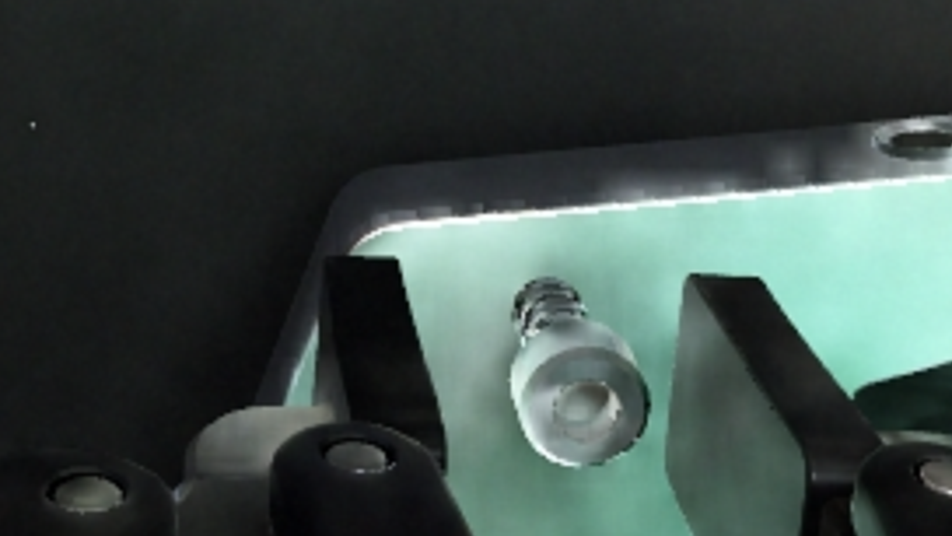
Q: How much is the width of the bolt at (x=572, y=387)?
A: 0.012 metres.
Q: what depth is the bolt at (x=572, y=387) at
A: 0.171 metres.
